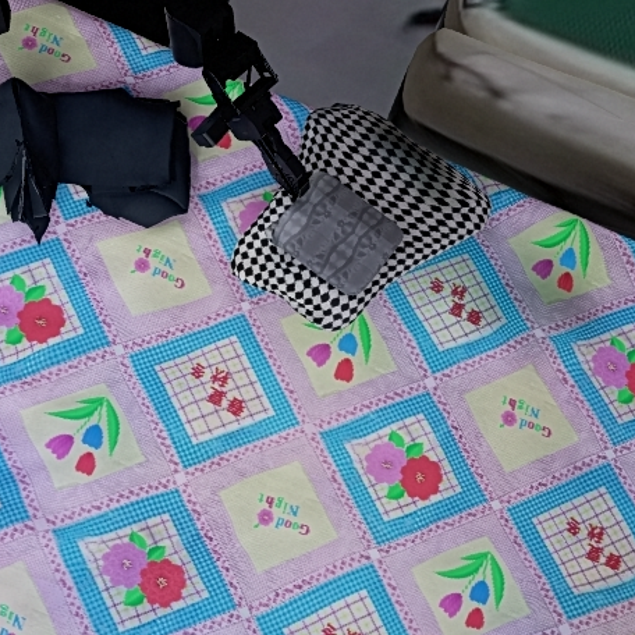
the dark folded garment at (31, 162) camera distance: 7 feet
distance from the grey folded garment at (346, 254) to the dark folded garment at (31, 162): 2 feet
